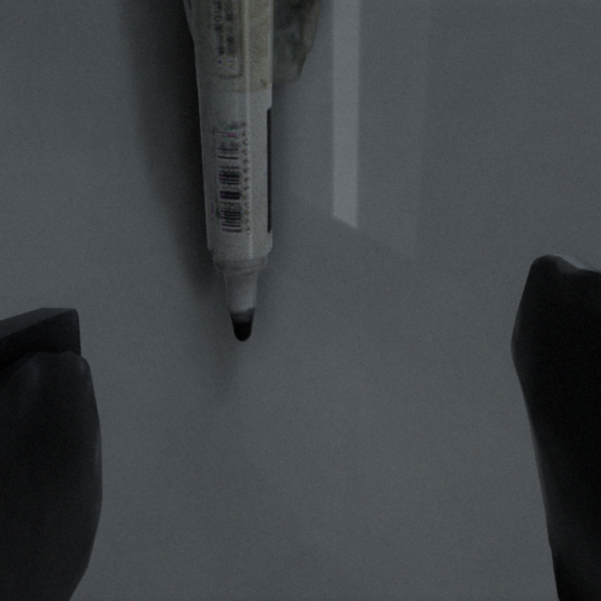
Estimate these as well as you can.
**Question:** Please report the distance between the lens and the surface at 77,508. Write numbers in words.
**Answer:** Seventy-five millimetres.

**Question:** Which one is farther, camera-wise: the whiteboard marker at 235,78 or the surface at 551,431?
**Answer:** The whiteboard marker at 235,78.

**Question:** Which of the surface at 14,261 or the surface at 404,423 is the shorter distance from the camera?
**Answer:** The surface at 14,261.

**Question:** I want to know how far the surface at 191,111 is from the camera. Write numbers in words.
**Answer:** One hundred fifty-seven millimetres.

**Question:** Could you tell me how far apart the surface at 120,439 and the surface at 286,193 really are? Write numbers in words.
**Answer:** Eighty-nine millimetres.

